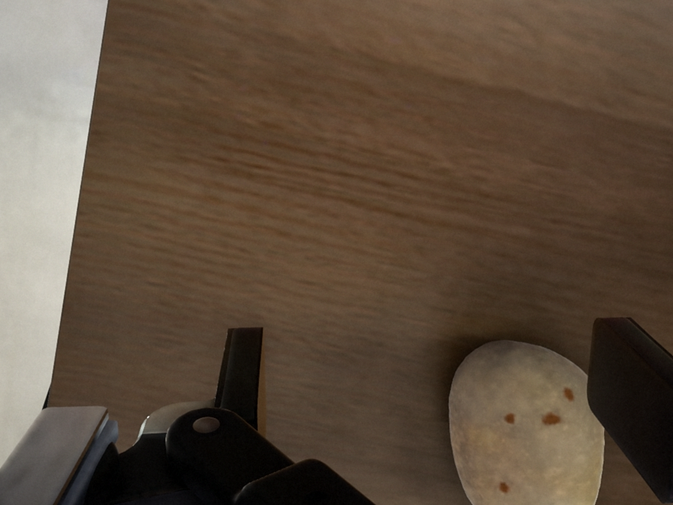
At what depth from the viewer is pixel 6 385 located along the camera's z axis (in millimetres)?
964

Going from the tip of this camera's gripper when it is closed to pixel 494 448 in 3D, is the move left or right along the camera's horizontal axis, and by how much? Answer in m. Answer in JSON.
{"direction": "right", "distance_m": 0.021}

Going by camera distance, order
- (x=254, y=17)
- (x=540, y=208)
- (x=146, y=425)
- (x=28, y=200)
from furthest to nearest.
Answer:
(x=28, y=200), (x=540, y=208), (x=254, y=17), (x=146, y=425)

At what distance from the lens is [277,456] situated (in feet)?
0.354

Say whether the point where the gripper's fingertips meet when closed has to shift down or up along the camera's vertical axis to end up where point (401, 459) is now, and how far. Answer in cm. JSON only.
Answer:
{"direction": "down", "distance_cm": 4.0}

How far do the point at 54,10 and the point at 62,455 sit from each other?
84.5 centimetres

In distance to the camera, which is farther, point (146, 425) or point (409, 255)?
point (409, 255)

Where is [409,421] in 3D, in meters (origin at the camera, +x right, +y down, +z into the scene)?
(0.022, 0.050, 0.227)

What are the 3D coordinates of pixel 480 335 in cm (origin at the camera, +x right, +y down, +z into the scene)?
(4.1, 2.4, 22.2)

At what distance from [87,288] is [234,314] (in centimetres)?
4.0

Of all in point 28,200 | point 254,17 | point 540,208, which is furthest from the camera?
point 28,200

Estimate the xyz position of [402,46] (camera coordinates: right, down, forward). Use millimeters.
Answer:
(17, -52, 197)

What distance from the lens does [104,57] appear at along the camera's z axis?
0.190 m

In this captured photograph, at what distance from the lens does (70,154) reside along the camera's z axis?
2.925ft

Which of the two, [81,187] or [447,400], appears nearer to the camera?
[81,187]

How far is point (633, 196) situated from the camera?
0.703 ft

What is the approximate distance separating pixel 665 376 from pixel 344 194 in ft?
0.318

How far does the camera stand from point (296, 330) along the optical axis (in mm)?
216

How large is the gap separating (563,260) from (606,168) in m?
0.028

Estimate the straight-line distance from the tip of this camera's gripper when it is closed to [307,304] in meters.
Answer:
0.050

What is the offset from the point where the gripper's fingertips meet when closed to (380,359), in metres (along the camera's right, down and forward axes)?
(-0.007, 0.009, 0.048)

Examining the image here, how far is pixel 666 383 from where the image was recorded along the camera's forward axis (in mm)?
134

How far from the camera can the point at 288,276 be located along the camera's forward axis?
8.31 inches

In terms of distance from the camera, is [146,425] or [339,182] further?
[339,182]

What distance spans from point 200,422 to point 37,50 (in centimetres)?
84.0

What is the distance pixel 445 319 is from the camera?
0.720ft

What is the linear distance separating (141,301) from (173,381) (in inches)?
0.98
